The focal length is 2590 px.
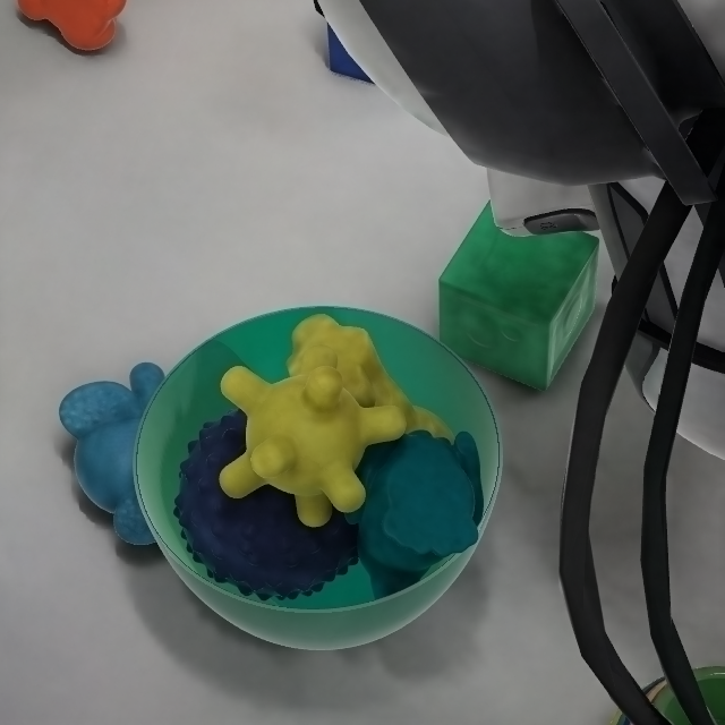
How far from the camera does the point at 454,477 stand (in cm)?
104.0

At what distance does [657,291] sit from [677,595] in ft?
1.179

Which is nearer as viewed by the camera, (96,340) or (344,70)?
(96,340)

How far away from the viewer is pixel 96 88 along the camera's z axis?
129.1 centimetres

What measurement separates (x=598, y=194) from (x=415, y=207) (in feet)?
1.655

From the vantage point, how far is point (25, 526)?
1143 millimetres

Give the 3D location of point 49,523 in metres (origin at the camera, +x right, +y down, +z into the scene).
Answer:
(-0.138, 0.071, 1.143)

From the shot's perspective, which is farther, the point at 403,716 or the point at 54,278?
the point at 54,278

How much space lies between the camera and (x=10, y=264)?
1.228 meters

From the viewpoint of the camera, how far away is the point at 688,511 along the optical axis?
1138 mm

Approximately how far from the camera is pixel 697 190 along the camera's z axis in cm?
47.8

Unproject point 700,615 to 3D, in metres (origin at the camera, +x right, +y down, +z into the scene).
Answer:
(0.144, 0.108, 1.107)

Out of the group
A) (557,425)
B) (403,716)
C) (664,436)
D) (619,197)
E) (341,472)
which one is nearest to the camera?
(664,436)

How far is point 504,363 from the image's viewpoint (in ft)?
3.851

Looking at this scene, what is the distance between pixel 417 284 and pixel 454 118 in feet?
2.399

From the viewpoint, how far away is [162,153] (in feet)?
4.152

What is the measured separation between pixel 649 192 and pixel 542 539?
430 millimetres

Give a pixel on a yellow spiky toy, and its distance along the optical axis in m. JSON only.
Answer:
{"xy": [310, 434], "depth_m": 1.011}
